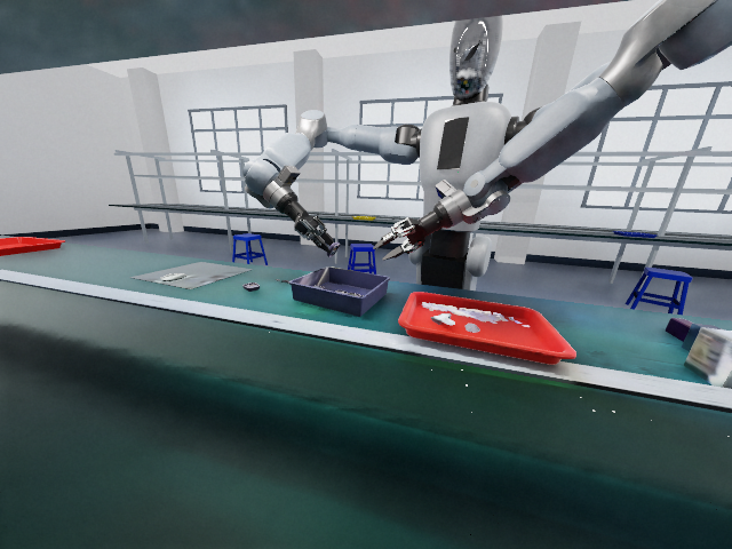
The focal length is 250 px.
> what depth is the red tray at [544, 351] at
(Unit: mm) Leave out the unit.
422
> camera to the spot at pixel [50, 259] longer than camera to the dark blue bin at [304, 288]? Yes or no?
Yes
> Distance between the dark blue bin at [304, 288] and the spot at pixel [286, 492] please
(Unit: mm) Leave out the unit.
455
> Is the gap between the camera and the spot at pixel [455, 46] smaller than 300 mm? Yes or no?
No
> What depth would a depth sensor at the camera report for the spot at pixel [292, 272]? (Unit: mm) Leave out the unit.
938
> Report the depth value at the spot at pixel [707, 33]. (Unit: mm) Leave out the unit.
340
